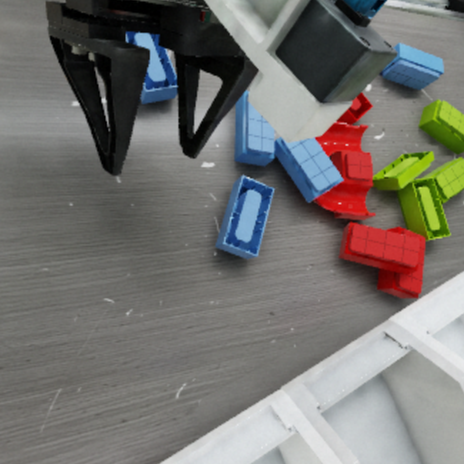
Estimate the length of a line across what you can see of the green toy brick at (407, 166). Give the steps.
Real span: about 6.9 cm
Endpoints: (377, 189), (429, 151)
Apparent span = sqrt((429 - 377)^2 + (189 - 151)^2) = 64 px
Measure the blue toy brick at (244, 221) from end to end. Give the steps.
Real span: about 6.7 cm
Endpoints: (235, 254), (256, 181)
Apparent span = sqrt((256 - 235)^2 + (254 - 181)^2) = 76 px
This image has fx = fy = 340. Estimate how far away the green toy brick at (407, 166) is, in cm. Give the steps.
Distance from the camera = focal length * real span / apparent span = 340 * 6.9 / 64 = 36.7 cm
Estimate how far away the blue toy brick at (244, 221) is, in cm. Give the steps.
Distance from the camera = focal length * real span / apparent span = 340 * 6.7 / 76 = 30.0 cm
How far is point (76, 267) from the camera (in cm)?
26.2
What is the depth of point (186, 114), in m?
0.235
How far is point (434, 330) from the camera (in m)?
0.292
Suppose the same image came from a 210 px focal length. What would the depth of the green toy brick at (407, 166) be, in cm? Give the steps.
Distance from the camera = focal length * real span / apparent span = 210 * 6.9 / 64 = 22.6 cm
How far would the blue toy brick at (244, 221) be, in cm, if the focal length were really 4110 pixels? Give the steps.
Distance from the camera = focal length * real span / apparent span = 4110 * 6.7 / 76 = 362.3 cm
